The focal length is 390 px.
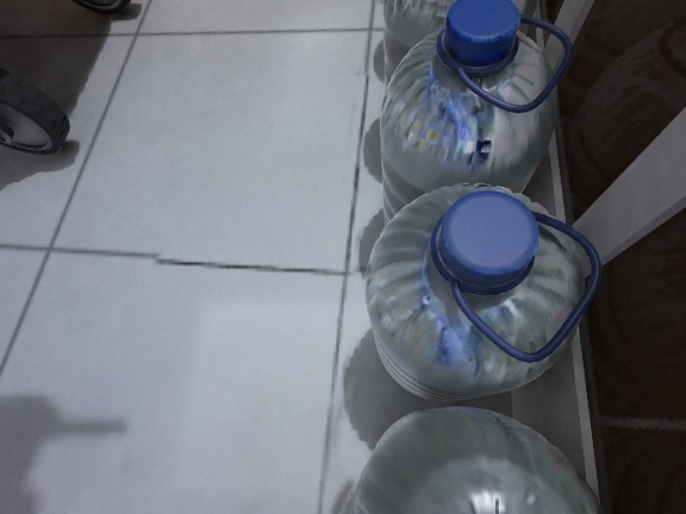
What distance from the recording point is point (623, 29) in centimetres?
26.2

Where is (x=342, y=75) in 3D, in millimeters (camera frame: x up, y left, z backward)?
(314, 1, -672)

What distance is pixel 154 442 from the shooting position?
487 mm

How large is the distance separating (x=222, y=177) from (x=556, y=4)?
48.8cm

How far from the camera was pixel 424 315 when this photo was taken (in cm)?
23.4

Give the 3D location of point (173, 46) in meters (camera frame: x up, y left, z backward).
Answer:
(0.402, 0.324, -0.747)

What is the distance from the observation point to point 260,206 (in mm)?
595

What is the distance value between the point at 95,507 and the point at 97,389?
0.449ft

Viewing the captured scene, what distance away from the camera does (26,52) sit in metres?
0.790

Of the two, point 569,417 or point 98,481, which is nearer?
point 569,417

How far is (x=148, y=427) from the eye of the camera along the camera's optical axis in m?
0.494

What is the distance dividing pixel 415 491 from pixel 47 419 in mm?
534

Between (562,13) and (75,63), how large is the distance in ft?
2.761

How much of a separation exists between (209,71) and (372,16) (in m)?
0.317

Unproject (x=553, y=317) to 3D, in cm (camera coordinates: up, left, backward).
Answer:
(-3.5, -12.2, -22.4)

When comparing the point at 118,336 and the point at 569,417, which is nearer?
the point at 569,417

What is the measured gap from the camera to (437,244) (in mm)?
221

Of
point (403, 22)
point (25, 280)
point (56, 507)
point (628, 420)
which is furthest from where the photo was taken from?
point (25, 280)

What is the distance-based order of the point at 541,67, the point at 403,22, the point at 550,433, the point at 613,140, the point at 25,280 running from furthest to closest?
the point at 25,280 > the point at 403,22 > the point at 550,433 > the point at 541,67 > the point at 613,140

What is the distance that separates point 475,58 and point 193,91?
585 millimetres

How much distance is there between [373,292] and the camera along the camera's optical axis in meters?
0.274

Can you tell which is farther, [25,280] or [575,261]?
[25,280]

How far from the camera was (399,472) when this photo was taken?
0.213 m
